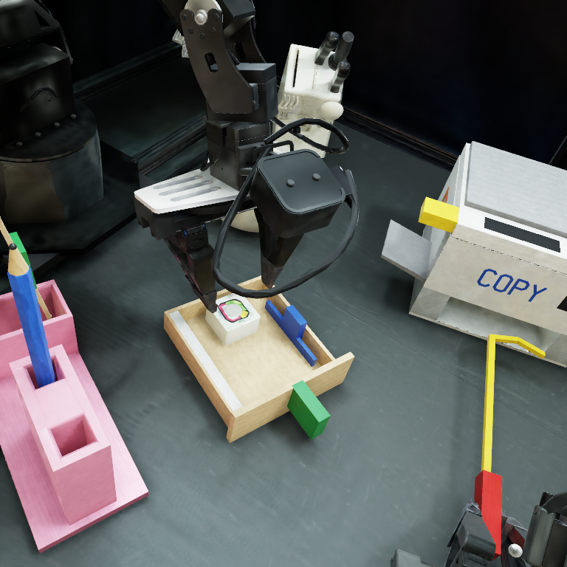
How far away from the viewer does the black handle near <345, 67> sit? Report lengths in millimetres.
606

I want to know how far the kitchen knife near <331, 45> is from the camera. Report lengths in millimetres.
618

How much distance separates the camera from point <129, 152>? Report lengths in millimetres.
687

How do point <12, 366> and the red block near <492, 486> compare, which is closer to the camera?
point <12, 366>

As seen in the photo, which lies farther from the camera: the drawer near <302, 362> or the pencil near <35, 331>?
drawer

